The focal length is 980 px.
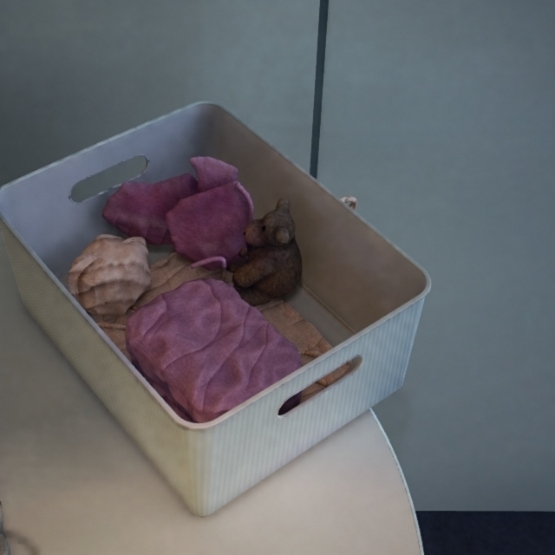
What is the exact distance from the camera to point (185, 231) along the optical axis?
1084mm

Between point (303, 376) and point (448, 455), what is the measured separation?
3.981 ft

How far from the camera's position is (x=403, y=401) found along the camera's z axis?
186.9cm

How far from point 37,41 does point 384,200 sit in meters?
0.56

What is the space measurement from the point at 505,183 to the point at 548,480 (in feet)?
2.87

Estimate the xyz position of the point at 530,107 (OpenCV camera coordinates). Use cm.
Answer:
(35.4, -23.7, 136.4)

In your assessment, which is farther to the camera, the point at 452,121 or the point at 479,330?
the point at 479,330

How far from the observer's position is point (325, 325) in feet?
3.61

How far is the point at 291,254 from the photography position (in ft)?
3.49

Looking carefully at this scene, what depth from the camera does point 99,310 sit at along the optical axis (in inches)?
42.41

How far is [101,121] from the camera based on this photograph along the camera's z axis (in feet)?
4.51

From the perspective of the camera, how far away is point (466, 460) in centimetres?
202.1

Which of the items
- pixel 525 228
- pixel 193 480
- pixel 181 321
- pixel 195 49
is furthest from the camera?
pixel 525 228

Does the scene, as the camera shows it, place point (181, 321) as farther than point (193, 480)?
Yes

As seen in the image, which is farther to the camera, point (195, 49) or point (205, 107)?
point (195, 49)

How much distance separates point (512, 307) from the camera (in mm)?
1672

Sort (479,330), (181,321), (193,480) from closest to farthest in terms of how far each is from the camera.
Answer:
(193,480)
(181,321)
(479,330)

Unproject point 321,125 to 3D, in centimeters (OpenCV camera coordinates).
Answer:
(6.2, -21.6, 138.3)

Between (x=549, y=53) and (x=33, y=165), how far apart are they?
745 millimetres

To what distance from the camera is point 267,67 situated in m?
1.31

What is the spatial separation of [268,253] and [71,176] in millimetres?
232

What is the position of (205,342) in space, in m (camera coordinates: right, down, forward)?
(-0.072, 0.064, 0.973)

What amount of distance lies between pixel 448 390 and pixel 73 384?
97.4 centimetres
